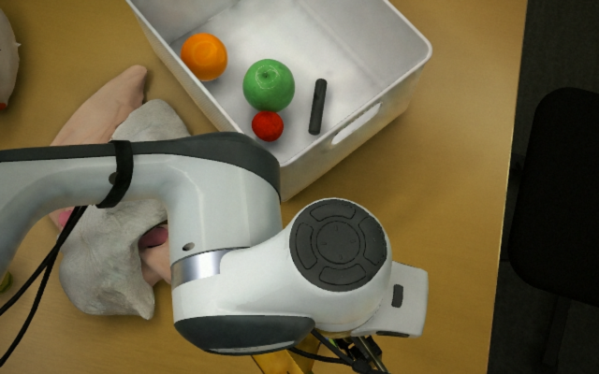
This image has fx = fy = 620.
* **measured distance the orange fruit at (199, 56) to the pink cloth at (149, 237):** 11.5 inches
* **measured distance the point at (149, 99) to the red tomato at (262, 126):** 8.2 inches
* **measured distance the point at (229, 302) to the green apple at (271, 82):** 20.8 inches
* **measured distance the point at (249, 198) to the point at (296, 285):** 3.6 inches
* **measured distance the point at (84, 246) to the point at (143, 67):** 12.8 inches
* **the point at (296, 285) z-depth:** 17.0 inches
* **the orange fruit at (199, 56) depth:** 37.9 inches
